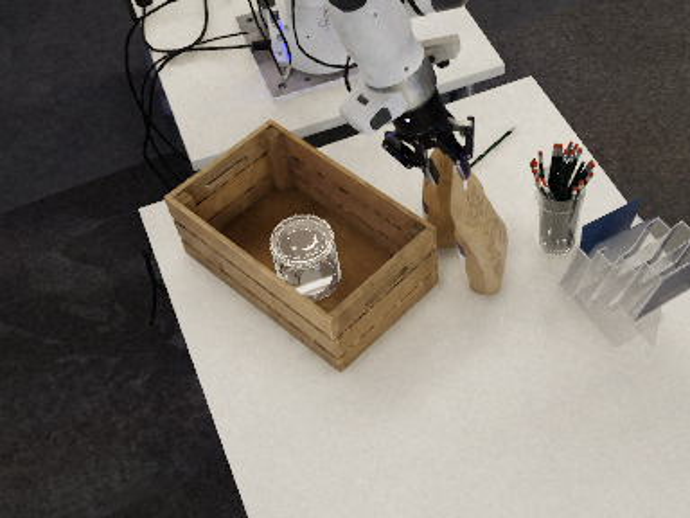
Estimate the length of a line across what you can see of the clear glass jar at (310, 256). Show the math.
Physical size ≈ 9.5 cm
Edge pixels: (275, 265), (335, 250)
Apparent size = √((335 - 275)² + (265 - 250)²) = 62 px
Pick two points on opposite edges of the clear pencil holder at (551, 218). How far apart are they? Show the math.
Physical size ≈ 6.6 cm
Edge pixels: (535, 217), (578, 222)
Apparent size = √((578 - 535)² + (222 - 217)²) = 43 px
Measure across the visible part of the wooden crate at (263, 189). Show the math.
Physical size ≈ 38.6 cm
Edge pixels: (210, 162), (405, 313)
Apparent size = √((405 - 210)² + (313 - 162)²) = 247 px
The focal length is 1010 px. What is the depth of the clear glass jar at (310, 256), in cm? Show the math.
Depth = focal length × physical size / apparent size = 1010 × 9.5 / 62 = 154.8 cm
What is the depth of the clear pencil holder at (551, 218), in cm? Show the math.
Depth = focal length × physical size / apparent size = 1010 × 6.6 / 43 = 155.0 cm
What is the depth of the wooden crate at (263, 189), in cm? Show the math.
Depth = focal length × physical size / apparent size = 1010 × 38.6 / 247 = 157.8 cm
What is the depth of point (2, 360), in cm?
238.8
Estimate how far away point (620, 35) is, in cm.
305.7
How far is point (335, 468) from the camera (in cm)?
140.4
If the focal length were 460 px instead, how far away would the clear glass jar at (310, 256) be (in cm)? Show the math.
Depth = focal length × physical size / apparent size = 460 × 9.5 / 62 = 70.5 cm
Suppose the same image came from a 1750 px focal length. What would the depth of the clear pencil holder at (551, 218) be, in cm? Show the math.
Depth = focal length × physical size / apparent size = 1750 × 6.6 / 43 = 268.6 cm
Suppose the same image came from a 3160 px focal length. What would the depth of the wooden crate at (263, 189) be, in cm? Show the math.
Depth = focal length × physical size / apparent size = 3160 × 38.6 / 247 = 493.8 cm
